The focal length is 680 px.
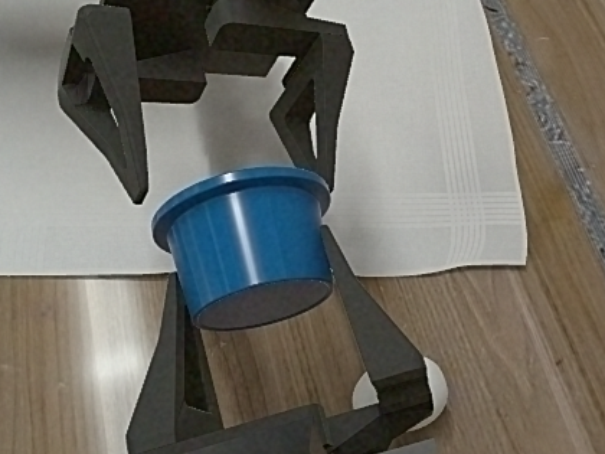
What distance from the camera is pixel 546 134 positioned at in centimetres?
52.2

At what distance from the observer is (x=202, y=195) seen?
0.270 metres

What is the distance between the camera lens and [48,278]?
17.48 inches

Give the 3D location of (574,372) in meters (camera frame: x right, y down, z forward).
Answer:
(0.180, 0.096, 0.448)

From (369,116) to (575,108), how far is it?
0.549ft

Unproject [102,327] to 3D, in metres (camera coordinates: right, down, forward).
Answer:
(-0.128, 0.064, 0.434)

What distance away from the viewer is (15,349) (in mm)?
424

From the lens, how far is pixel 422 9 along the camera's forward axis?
558 millimetres

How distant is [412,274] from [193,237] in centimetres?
22.5

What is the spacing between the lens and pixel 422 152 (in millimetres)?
504

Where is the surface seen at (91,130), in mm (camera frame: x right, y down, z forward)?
(-96, -44, 307)

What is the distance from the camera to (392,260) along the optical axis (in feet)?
1.531

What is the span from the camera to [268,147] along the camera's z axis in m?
0.495

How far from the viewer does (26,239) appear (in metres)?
0.451
